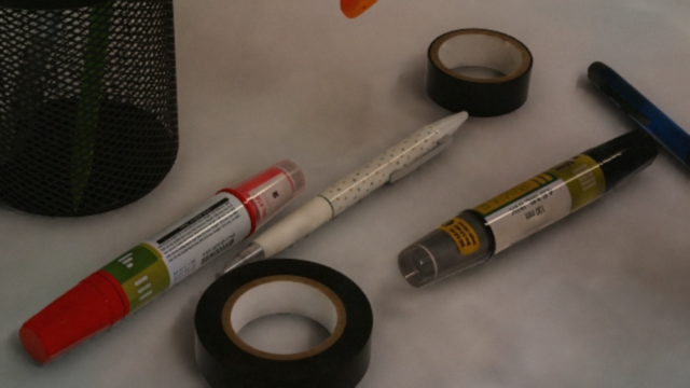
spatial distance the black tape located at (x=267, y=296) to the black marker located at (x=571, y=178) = 13.3 centimeters
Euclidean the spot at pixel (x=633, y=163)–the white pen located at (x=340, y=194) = 12.1 centimeters
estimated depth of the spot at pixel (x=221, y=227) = 50.4 centimeters
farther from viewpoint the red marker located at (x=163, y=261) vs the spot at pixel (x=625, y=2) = the spot at pixel (x=625, y=2)
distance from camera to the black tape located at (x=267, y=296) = 48.5 centimeters
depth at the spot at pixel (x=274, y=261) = 49.0 centimeters
